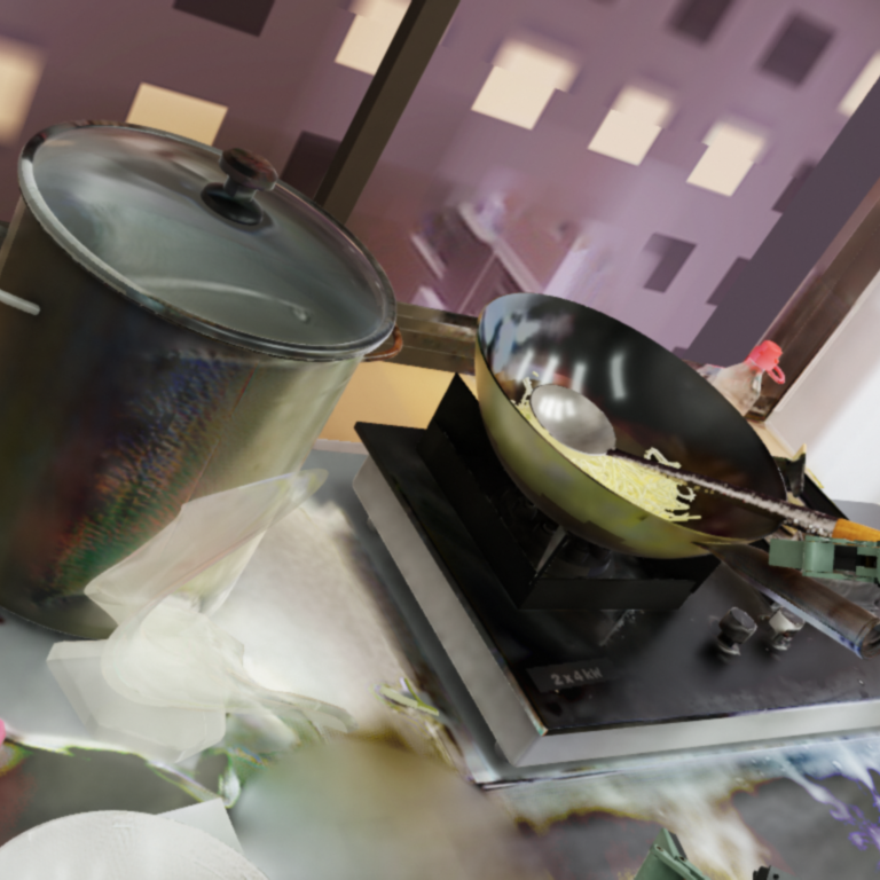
### What is the length of the glass pot lid @ x=289, y=260 at its widest or tallest, whichever is longer? Reply in plain English.
That's around 31.2 cm.

### I'd like to know which is nearer the camera: the glass pot lid @ x=289, y=260 or the steel ladle @ x=564, y=424. Reply in plain English.
It looks like the glass pot lid is nearer.

### How far does the translucent plastic bag @ x=166, y=709 sit from the steel ladle @ x=564, y=424? Reply in plain English.
Around 54.8 cm.

